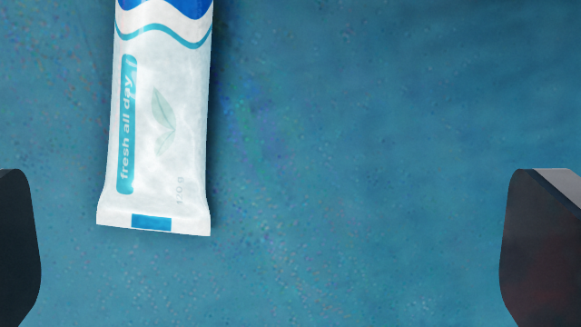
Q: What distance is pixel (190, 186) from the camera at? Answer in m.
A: 0.268 meters
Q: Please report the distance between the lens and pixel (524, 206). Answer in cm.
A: 8.6 centimeters
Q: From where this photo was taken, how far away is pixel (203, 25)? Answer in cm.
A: 23.7 centimeters
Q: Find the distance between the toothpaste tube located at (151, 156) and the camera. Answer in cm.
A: 25.7 centimeters
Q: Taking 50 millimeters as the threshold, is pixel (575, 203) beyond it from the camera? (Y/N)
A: Y
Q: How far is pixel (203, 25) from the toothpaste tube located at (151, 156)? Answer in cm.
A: 6.0 centimeters
